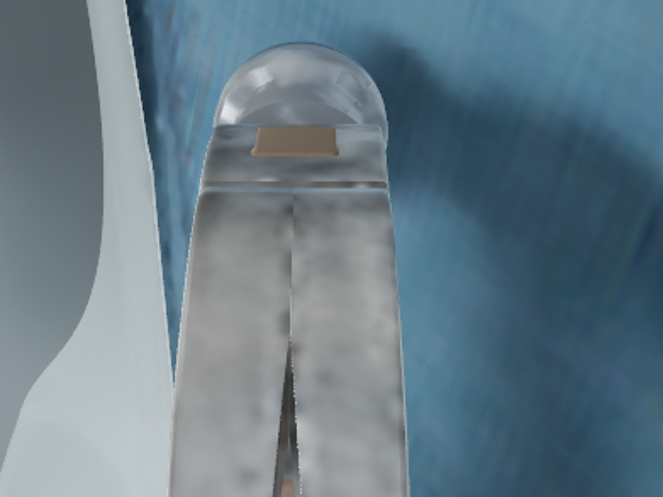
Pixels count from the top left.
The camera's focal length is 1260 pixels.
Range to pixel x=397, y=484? 10.9 centimeters
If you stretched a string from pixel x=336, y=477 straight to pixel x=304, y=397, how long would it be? 0.8 centimeters
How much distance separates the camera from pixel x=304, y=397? 11.3 centimeters
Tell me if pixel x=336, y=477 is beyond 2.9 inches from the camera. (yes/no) yes
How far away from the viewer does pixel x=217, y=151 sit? 13.8 centimeters
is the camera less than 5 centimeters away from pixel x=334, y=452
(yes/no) no
